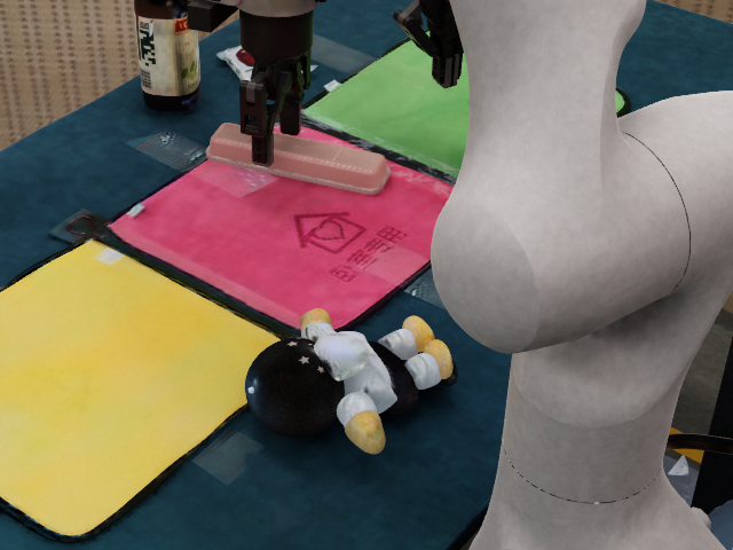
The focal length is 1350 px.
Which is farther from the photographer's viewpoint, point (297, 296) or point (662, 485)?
point (297, 296)

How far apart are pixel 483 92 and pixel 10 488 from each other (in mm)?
549

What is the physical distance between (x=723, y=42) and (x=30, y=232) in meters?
0.905

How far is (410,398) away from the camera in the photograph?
1143mm

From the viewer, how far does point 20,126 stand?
2070 millimetres

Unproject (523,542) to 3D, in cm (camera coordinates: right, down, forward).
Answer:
(10.8, 18.3, 92.0)

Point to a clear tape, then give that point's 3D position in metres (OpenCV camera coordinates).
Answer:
[221, 463], at (-0.120, 0.156, 1.118)

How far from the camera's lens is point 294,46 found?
1.352 metres

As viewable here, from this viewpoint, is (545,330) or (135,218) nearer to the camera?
(545,330)

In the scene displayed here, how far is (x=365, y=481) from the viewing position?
1105 mm

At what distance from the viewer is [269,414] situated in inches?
43.60

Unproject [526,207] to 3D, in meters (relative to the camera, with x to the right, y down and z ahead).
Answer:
(0.086, -0.036, 0.727)

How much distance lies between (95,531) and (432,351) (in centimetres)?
31.9

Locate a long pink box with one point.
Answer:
(372, 170)

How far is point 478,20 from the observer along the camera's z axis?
76.5cm

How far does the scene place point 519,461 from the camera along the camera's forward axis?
899 millimetres

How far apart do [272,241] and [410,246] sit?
0.458 feet

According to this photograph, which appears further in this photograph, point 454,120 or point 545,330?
point 454,120

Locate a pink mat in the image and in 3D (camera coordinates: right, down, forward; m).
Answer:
(225,240), at (-0.142, -0.035, 1.356)

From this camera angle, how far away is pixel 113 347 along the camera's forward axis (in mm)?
1223
